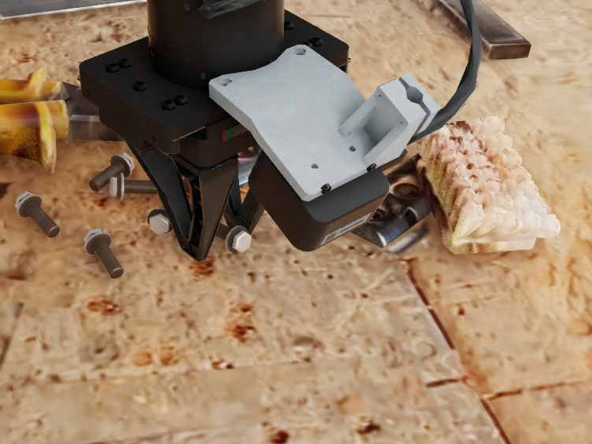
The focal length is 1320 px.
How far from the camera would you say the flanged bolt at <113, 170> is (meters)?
0.656
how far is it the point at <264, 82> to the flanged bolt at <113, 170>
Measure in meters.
0.149
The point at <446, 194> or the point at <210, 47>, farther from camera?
point at <446, 194>
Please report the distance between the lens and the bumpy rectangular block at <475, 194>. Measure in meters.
0.630
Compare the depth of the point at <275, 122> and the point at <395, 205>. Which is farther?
point at <395, 205>
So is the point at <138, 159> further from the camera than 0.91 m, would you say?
no
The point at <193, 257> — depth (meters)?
0.615
